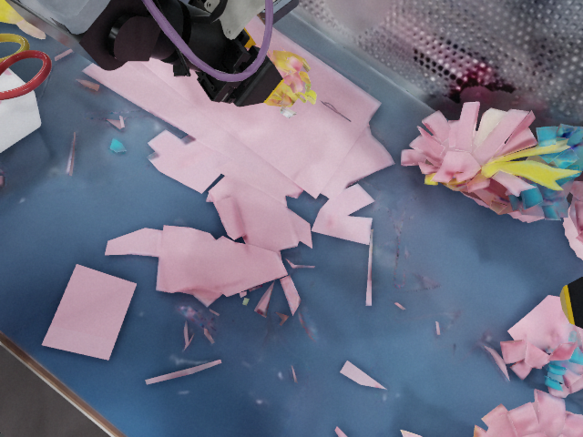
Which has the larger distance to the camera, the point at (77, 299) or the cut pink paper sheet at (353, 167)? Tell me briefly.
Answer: The cut pink paper sheet at (353, 167), I'd say.
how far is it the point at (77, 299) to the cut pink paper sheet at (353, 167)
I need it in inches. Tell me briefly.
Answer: That's roughly 13.8 inches.
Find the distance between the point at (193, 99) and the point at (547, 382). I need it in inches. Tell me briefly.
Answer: My estimate is 20.3 inches.
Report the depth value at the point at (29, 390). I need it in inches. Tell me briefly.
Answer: I'd say 39.8 inches.
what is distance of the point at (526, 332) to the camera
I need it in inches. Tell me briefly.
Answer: About 21.1 inches from the camera.
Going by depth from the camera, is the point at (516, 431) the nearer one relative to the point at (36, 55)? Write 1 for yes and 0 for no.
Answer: 1
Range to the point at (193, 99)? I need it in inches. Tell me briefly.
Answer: That's 22.8 inches.
